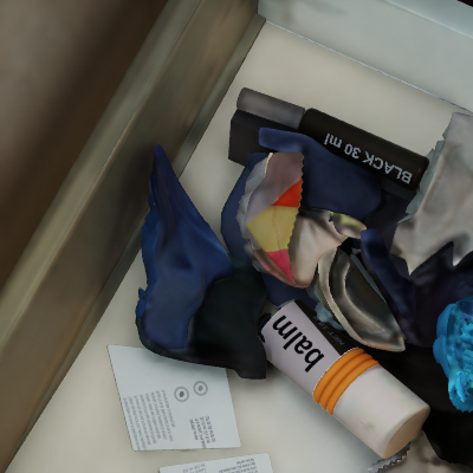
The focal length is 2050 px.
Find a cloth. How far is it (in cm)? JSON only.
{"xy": [276, 192], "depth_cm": 94.0}
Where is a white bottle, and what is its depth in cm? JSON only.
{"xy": [291, 337], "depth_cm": 96.3}
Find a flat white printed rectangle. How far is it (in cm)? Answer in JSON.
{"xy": [174, 395], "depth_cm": 97.1}
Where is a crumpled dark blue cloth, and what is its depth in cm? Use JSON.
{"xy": [170, 296], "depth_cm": 95.5}
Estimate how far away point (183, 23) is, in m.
0.972
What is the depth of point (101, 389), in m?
0.971
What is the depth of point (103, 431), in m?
0.963
